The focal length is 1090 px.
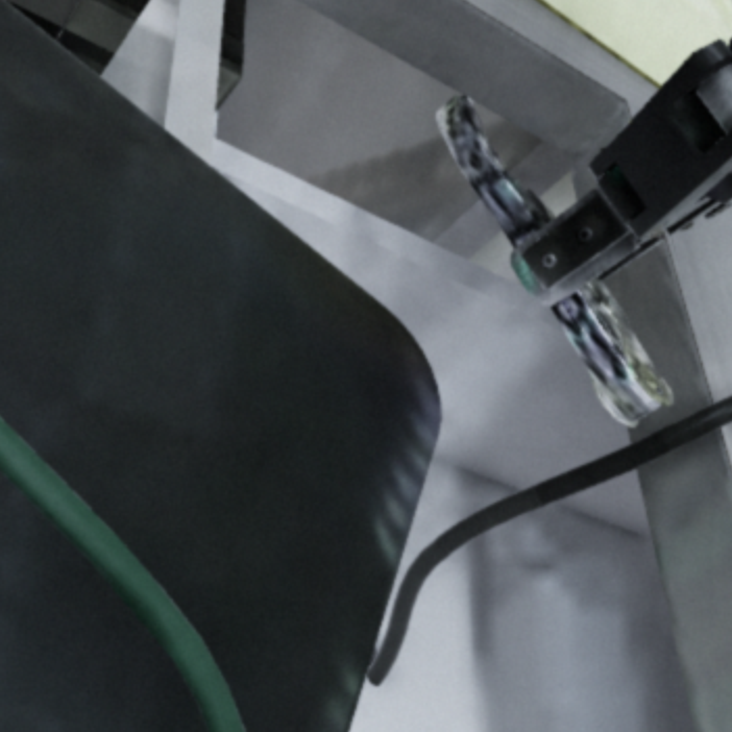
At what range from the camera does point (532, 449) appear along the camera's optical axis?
56.7cm

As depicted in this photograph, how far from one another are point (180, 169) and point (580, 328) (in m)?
0.142

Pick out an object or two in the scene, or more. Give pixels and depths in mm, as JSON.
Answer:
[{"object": "mottled bar", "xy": [607, 340], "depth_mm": 332}, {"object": "black power cable", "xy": [670, 441], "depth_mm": 379}]

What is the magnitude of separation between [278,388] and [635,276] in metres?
0.249

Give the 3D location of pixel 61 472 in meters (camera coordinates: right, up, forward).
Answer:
(-0.054, -0.019, 0.193)

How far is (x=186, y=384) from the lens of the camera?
22.2 centimetres

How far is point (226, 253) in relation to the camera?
0.816ft

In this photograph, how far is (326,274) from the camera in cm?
26.7

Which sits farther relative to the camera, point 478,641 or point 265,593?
point 478,641

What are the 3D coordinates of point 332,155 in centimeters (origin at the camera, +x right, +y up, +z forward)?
(-2.3, 14.5, 74.1)

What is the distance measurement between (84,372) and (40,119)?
0.208ft

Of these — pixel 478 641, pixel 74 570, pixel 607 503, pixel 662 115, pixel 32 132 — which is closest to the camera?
pixel 74 570

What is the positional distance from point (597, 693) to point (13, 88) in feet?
1.427

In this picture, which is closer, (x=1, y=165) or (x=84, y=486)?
(x=84, y=486)

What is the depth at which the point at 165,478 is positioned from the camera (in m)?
0.207

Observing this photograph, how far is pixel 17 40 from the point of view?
0.241 m

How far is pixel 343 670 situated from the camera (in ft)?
0.690

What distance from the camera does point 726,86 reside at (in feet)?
0.814
